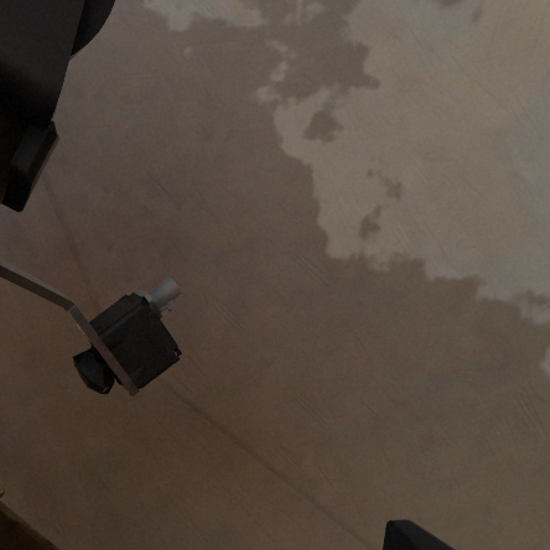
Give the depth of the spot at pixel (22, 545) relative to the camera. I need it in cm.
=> approx. 35.1 cm
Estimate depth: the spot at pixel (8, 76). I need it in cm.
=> approx. 21.7 cm
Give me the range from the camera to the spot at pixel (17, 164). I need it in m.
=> approx. 0.239 m
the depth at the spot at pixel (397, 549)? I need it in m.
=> approx. 0.102 m
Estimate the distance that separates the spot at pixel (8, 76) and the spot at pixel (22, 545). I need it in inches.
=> approx. 9.1 in
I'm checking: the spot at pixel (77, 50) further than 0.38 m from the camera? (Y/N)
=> N
